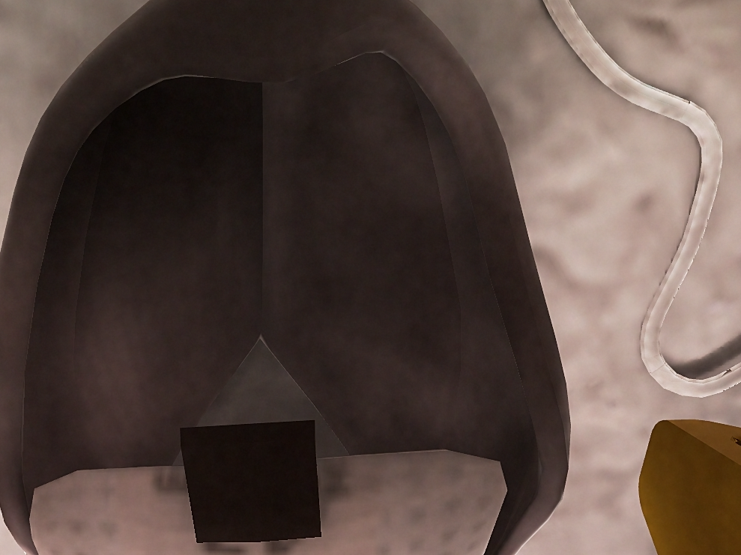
**Question:** Where does the loose white lace at column 688, row 388 sit, left or right, with respect to the gripper?
1) right
2) left
**Answer:** 1

**Question:** Where is the spot at column 431, row 432 left-right relative to the gripper fingers, and how far?
1) 3.3 cm right
2) 3.3 cm left
**Answer:** 1

**Question:** For a straight-on approach to the spot at column 427, row 157, what lateral and vertical repositioning does the gripper need first?
1) 3.0 cm left, 1.8 cm up
2) 3.0 cm right, 1.8 cm up
**Answer:** 2

**Question:** Going 4.5 cm along the direction the fingers point: short of the loose white lace at column 688, row 388 still?
1) No
2) Yes
**Answer:** 2

**Question:** find the forward offset of the spot at column 358, row 359 from the fingertips along the gripper's pointing direction
1) 5.6 cm
2) 3.0 cm
**Answer:** 1

**Question:** Determine the axial distance between the fingertips and the spot at column 431, row 432.
1) 15.6 cm
2) 29.5 cm
3) 4.4 cm
4) 8.3 cm
**Answer:** 3

**Question:** Relative to the gripper, how far over to the left or right is the spot at column 358, row 359?
**Answer:** 1.9 cm right

**Question:** What's the depth of the spot at column 427, row 157 in this frame?
1) 7.5 cm
2) 14.0 cm
**Answer:** 2

